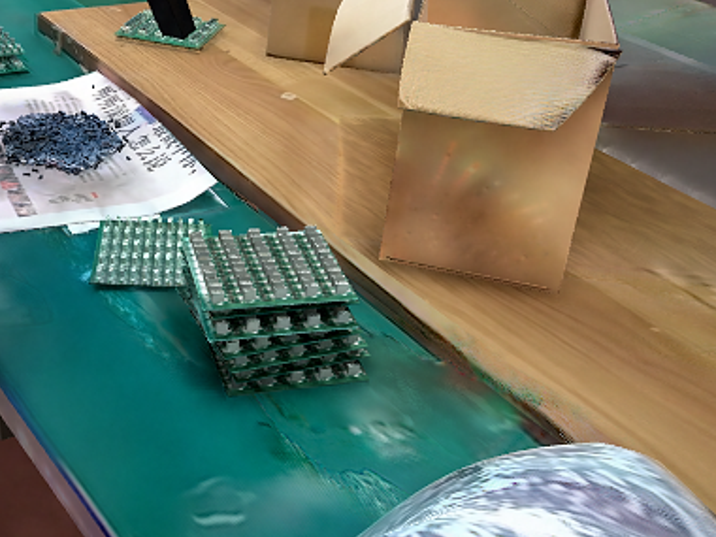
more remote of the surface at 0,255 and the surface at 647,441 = The surface at 0,255
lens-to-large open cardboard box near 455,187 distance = 702mm
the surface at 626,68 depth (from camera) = 1169mm
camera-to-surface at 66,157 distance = 872mm
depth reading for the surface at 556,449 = 553mm
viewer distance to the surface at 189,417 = 610mm
